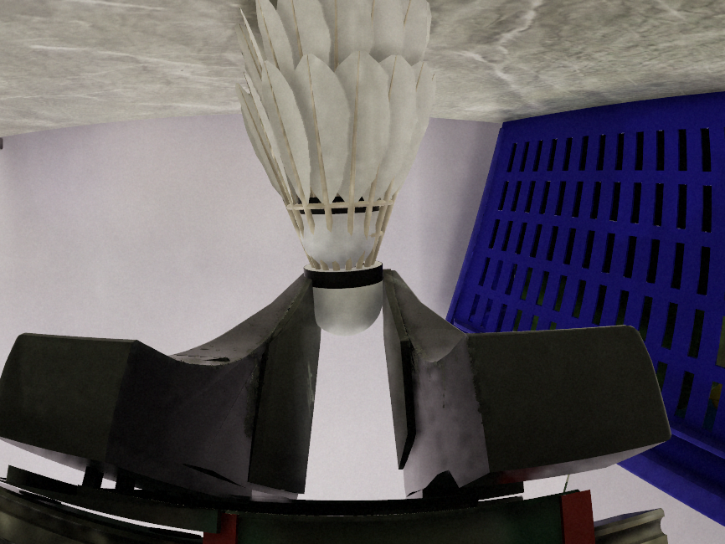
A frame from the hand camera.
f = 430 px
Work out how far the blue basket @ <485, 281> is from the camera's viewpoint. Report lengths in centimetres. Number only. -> 36.8
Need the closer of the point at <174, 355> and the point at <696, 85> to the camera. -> point at <174, 355>
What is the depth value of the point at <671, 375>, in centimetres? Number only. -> 19.4
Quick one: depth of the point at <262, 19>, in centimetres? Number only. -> 10.6
